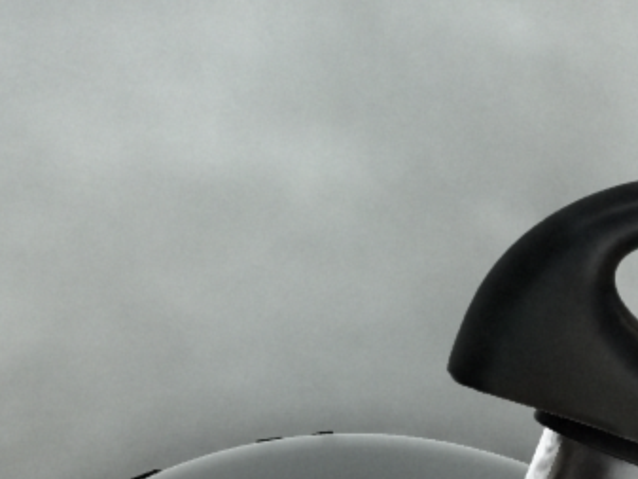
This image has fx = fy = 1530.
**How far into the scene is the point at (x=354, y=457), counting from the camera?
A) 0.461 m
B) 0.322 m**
B) 0.322 m

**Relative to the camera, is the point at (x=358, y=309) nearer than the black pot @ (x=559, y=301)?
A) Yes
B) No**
B) No

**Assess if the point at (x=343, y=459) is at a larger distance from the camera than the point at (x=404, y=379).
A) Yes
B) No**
B) No

